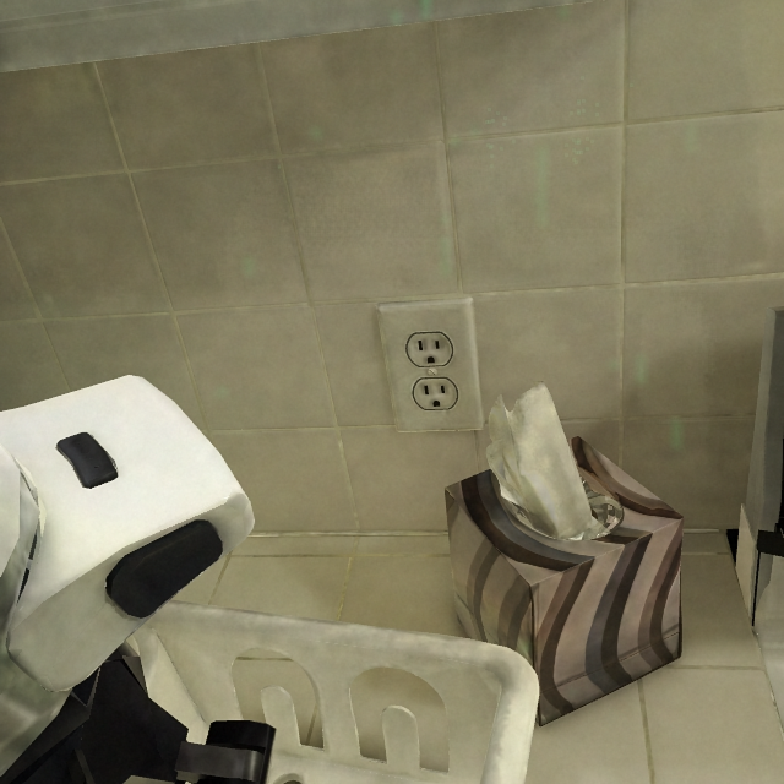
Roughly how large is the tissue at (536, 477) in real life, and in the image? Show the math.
True size ≈ 8.3 cm
Edge pixels: (512, 410), (559, 538)
Size in pixels = sqrt((559 - 512)^2 + (538 - 410)^2) = 136 px
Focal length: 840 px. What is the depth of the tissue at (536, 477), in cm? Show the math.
Depth = focal length * true size / size in pixels = 840 * 8.3 / 136 = 51.3 cm
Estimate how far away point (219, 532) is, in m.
0.221
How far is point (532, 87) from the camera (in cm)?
51.1
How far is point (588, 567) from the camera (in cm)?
49.3
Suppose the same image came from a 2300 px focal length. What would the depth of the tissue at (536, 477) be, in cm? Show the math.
Depth = focal length * true size / size in pixels = 2300 * 8.3 / 136 = 140.4 cm
